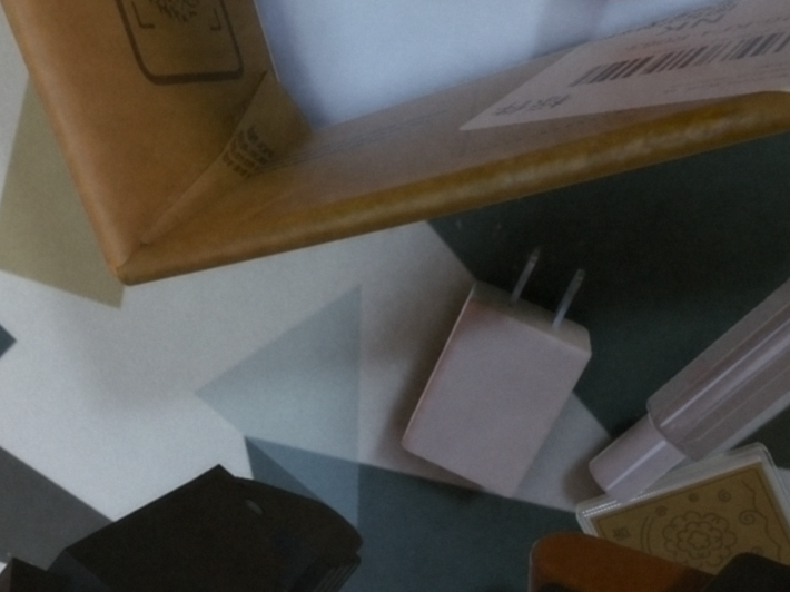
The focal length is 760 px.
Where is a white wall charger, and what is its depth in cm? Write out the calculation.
Location: (502, 338)
Opposite edges: (448, 338), (569, 395)
Apparent span = √((569 − 448)² + (395 − 338)²) = 134 px
Real span ≈ 3.5 cm
Distance = focal length × real span ÷ apparent span = 760 × 3.5 ÷ 134 = 19.9 cm
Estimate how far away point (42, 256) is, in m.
0.246
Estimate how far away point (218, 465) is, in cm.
12.1
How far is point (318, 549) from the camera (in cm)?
12.2
